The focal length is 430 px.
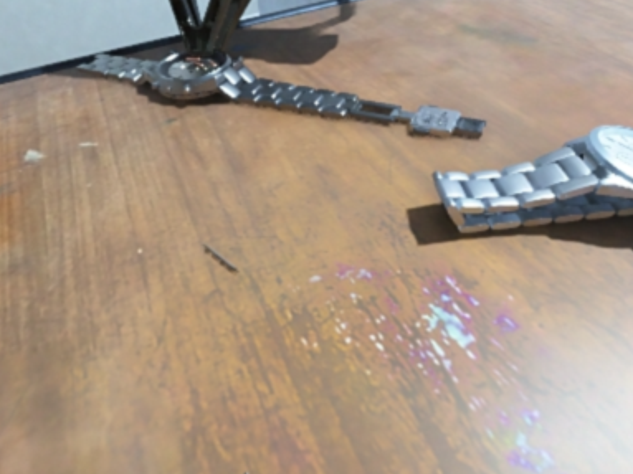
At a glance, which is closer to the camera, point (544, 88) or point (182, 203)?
point (182, 203)

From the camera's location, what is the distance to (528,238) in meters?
0.154

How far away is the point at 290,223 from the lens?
167mm

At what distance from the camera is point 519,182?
0.507ft

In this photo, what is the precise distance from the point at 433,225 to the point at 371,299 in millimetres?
42

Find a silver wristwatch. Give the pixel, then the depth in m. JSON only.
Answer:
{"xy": [172, 76], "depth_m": 0.243}

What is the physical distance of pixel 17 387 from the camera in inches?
4.85

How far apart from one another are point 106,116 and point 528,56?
9.33 inches

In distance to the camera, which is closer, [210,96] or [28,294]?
[28,294]

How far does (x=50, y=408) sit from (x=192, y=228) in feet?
0.250

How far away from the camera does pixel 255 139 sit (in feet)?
0.691

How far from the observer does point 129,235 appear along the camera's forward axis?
0.167 m

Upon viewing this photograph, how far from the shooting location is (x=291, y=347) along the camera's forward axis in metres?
0.127

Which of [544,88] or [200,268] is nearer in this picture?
[200,268]

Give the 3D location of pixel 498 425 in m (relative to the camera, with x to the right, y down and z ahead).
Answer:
(0.046, 0.048, 0.108)

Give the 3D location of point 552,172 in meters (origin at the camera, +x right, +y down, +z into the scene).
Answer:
(0.082, -0.022, 0.153)

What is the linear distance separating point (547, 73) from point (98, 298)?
24.5 centimetres

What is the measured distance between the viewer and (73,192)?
0.621ft
